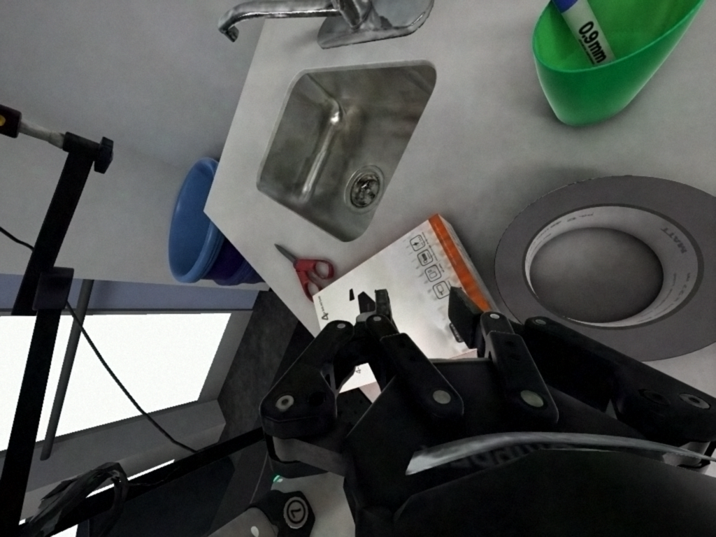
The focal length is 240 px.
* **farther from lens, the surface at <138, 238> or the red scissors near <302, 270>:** the surface at <138, 238>
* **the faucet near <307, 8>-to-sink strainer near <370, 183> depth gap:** 21.6 cm
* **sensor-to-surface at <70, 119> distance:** 86.2 cm
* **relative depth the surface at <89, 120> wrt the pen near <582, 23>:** 71.5 cm
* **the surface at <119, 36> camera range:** 67.6 cm
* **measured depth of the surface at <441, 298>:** 22.1 cm
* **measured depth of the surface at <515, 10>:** 25.4 cm
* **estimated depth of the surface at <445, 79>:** 29.4 cm
